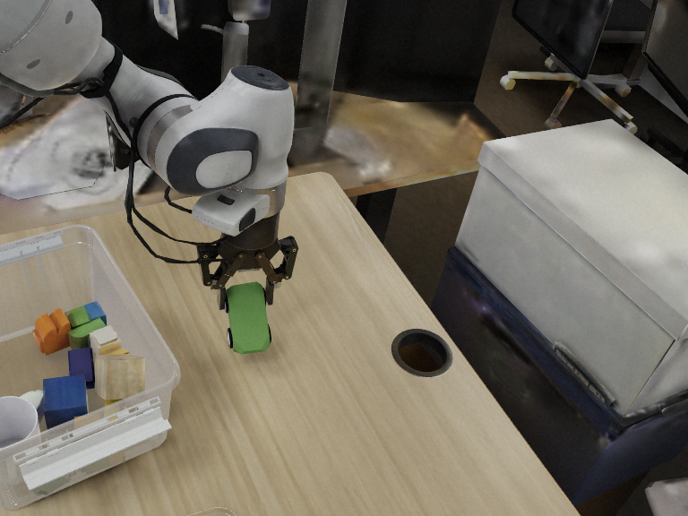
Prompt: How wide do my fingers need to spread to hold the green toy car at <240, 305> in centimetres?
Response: 5.4

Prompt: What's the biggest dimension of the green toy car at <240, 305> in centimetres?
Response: 9.7

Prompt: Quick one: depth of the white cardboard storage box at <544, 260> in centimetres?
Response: 130.5

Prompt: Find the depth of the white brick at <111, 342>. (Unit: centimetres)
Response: 103.6

